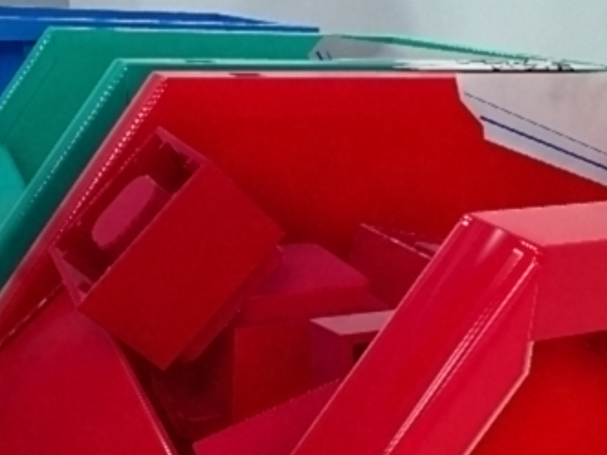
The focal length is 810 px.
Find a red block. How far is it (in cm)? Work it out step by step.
Pixel: (153, 292)
Edge pixels: (102, 326), (231, 181)
Span in the image = √((231 - 102)² + (326 - 181)²) = 194 px
True span ≈ 3.1 cm
Distance = focal length × true span / span in the image = 810 × 3.1 / 194 = 12.9 cm
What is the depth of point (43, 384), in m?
0.13
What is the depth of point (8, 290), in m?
0.16
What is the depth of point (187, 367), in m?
0.17
